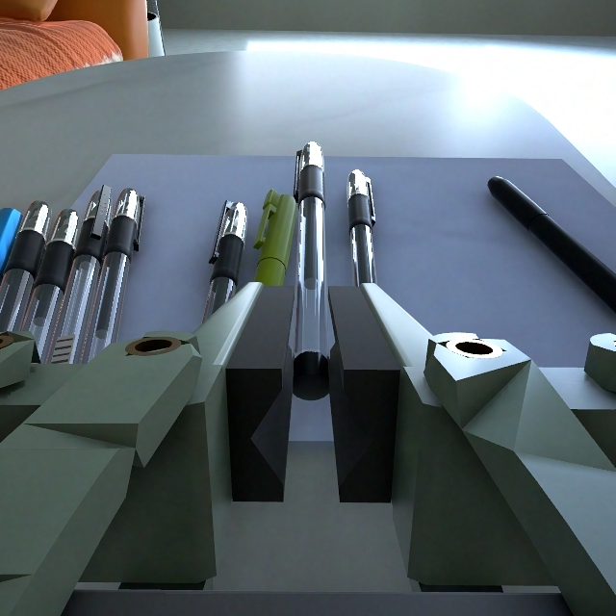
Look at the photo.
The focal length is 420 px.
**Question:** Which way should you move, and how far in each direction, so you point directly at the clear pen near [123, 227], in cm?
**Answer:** left: 8.3, up: 1.7

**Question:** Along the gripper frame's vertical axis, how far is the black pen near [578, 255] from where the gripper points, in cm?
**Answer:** up: 0.7

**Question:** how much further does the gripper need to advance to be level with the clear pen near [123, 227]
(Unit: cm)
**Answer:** 9.1

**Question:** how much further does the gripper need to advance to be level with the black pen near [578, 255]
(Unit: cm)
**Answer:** 7.5

